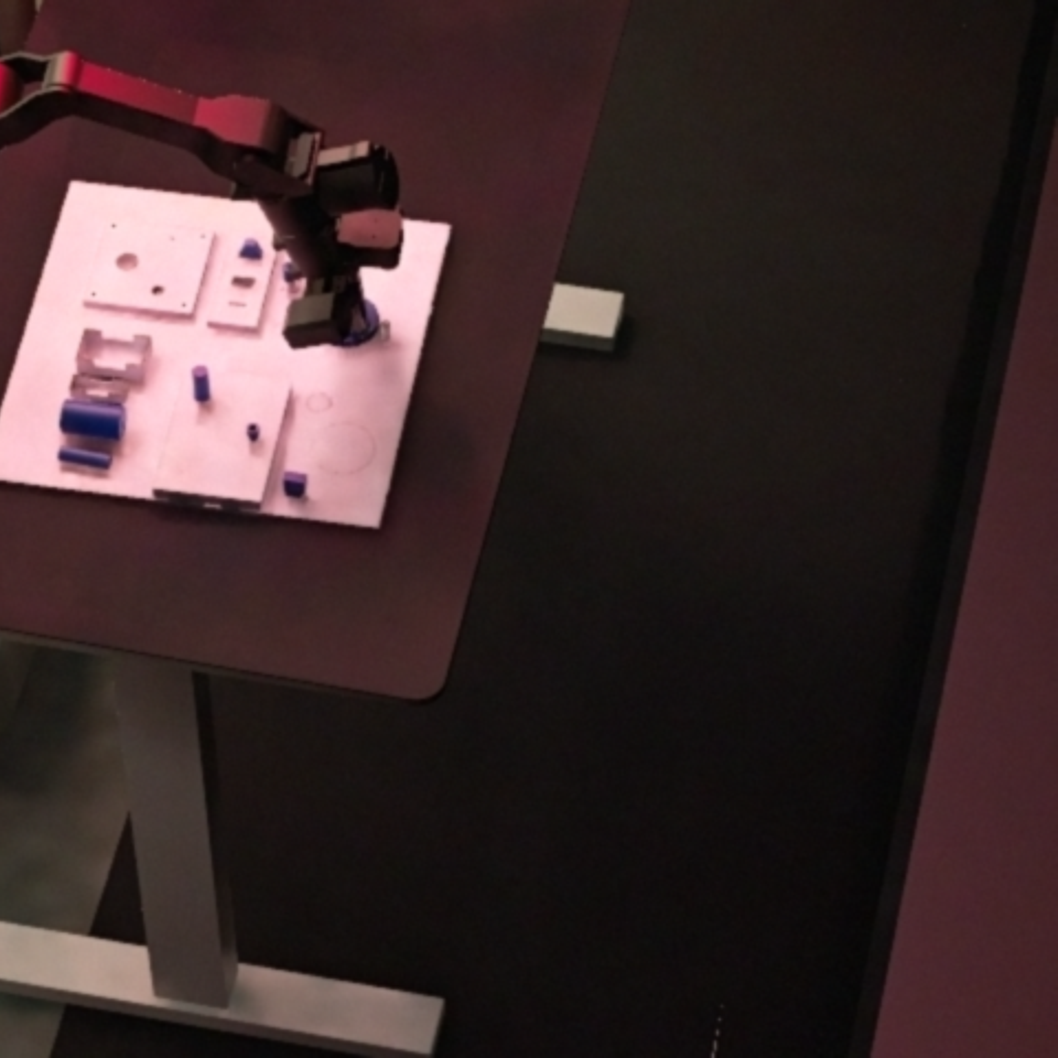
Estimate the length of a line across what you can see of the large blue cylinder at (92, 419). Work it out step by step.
Actual span ≈ 6.3 cm
Edge pixels: (59, 415), (125, 424)
Apparent span = √((125 - 59)² + (424 - 415)²) = 67 px
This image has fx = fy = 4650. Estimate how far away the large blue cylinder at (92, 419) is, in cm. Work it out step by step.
Distance from the camera = focal length × actual span / apparent span = 4650 × 6.3 / 67 = 437.2 cm
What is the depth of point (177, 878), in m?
4.698
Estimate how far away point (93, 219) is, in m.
4.603
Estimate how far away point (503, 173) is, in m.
4.628
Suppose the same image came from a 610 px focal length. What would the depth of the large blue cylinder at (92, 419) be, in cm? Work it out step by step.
Distance from the camera = focal length × actual span / apparent span = 610 × 6.3 / 67 = 57.4 cm
